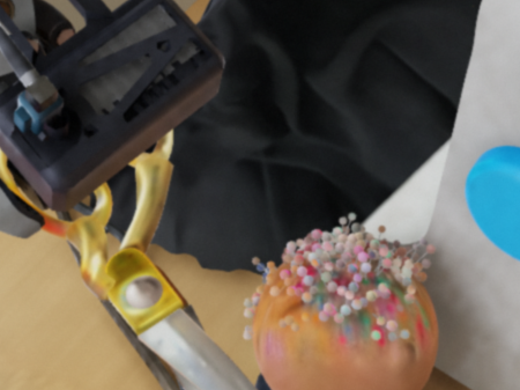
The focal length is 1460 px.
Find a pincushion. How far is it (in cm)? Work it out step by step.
Location: (328, 300)
Edge pixels: (253, 344), (437, 344)
Apparent size = 437 - 253 = 184 px
Real size ≈ 7.8 cm
Depth = focal length · real size / apparent size = 1460 · 7.8 / 184 = 61.9 cm
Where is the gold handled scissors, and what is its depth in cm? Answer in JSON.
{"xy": [215, 372], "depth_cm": 50.9}
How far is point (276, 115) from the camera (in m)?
0.787
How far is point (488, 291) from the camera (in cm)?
63.0
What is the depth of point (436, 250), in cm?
64.1
